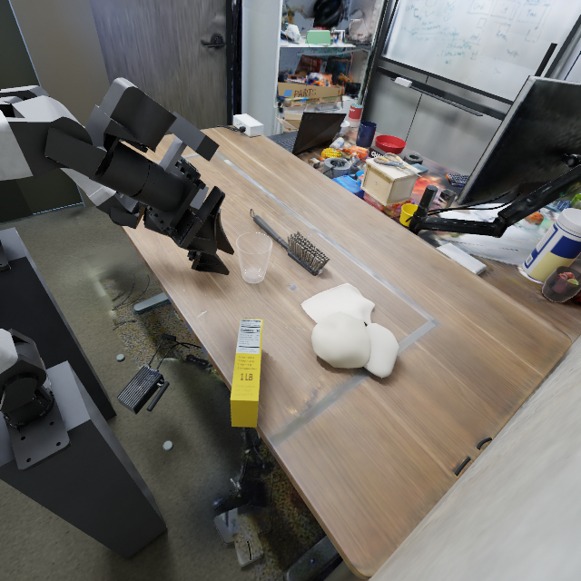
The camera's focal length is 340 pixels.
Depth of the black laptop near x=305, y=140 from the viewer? roughly 151.4 centimeters
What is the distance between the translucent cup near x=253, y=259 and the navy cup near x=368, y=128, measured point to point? roughly 122.9 centimeters
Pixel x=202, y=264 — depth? roughly 78.2 centimeters
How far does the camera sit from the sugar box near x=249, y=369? roughly 56.4 centimeters
